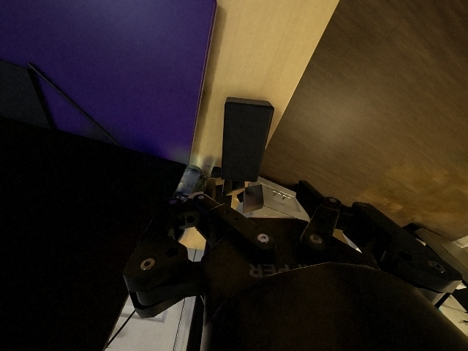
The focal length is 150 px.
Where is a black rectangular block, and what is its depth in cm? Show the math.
Location: (250, 130)
Endpoints: (242, 181), (250, 98)
Size in the image = √((250 − 242)² + (181 − 98)²) = 83 px
Physical size ≈ 14.6 cm
Distance = focal length × physical size ÷ size in the image = 150 × 14.6 ÷ 83 = 26.4 cm
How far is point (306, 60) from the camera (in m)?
0.229
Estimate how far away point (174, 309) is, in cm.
87.5
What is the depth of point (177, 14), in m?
0.186
